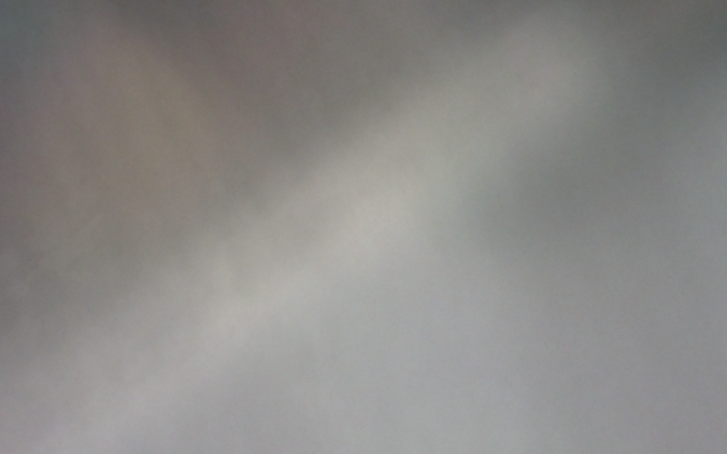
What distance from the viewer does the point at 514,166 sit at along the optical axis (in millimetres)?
705

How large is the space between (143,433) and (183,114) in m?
0.23

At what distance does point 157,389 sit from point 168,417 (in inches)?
0.83

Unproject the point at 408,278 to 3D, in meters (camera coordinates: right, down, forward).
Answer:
(0.028, 0.032, 0.740)

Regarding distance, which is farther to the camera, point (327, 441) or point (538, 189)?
point (327, 441)

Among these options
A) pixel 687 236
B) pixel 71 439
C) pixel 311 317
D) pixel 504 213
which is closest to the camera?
pixel 687 236

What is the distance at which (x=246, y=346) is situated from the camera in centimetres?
79.2

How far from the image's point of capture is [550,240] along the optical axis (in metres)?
0.70

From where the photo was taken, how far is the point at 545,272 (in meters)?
0.70

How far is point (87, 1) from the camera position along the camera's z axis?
0.82 meters

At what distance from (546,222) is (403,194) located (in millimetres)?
93

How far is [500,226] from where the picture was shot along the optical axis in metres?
0.71

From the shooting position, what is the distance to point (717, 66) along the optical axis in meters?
0.65

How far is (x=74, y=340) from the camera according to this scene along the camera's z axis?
0.85 m

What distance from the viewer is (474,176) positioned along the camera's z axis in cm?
71.6

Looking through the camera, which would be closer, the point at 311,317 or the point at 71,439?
the point at 311,317

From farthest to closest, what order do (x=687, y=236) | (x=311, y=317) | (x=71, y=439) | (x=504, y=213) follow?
(x=71, y=439)
(x=311, y=317)
(x=504, y=213)
(x=687, y=236)

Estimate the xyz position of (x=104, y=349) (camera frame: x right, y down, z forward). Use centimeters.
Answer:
(-18.6, 8.8, 84.1)

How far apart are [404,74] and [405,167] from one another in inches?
2.28

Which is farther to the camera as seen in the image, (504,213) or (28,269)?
(28,269)

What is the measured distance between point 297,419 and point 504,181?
21.5 cm

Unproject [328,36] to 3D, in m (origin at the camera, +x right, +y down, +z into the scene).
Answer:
(-0.022, -0.123, 0.748)

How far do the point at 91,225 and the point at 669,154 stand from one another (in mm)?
409
